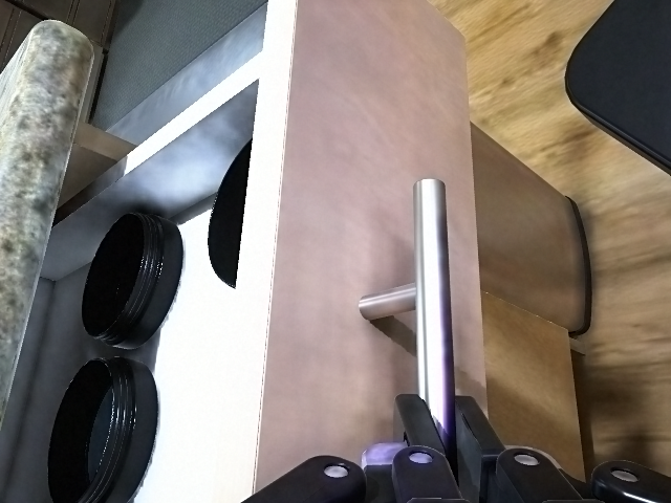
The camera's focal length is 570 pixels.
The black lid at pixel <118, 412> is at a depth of 332 mm.
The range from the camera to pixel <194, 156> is 344 mm.
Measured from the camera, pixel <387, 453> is 133 mm away.
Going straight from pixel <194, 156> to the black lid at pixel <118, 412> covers 157 mm.
